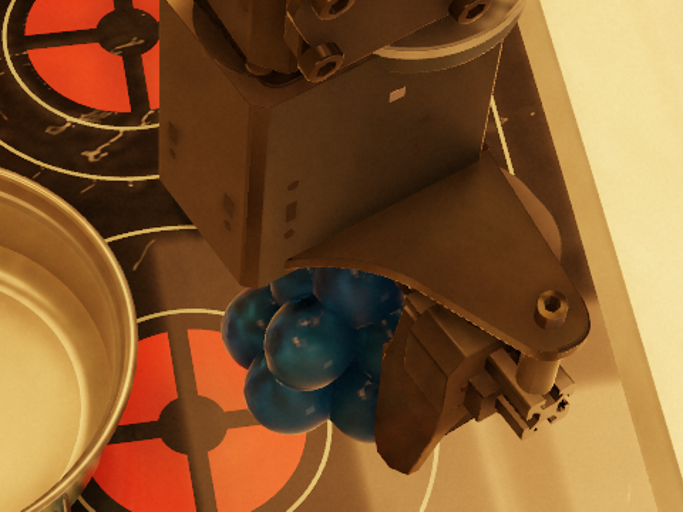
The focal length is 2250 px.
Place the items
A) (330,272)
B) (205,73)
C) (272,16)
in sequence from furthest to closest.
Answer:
(330,272) > (205,73) > (272,16)

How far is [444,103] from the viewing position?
34.7cm

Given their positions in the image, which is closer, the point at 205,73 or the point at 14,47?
the point at 205,73

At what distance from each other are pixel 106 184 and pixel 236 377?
62 millimetres

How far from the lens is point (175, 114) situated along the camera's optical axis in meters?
0.35

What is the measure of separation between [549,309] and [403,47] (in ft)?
0.17

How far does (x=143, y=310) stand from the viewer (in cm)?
51.1

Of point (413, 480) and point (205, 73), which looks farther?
point (413, 480)

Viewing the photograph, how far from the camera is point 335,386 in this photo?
41.1cm

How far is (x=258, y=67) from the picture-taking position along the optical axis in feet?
1.04

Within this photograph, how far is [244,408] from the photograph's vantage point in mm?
498

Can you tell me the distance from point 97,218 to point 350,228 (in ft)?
0.58

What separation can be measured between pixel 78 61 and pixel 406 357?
0.20m

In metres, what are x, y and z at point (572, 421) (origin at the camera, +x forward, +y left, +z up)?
(0.501, -0.052, -0.037)

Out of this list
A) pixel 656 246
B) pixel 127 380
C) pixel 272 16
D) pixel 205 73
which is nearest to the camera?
pixel 272 16

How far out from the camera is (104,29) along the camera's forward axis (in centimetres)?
55.8

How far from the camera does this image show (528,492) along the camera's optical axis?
1.607 ft

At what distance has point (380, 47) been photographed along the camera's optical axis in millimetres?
311

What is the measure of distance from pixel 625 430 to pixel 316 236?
0.17 metres

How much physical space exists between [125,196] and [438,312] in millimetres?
176

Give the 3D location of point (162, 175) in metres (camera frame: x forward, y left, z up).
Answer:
(0.365, 0.029, 0.013)

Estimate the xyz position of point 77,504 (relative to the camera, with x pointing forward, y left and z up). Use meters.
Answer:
(0.483, 0.057, -0.053)

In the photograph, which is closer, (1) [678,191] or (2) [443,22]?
(2) [443,22]
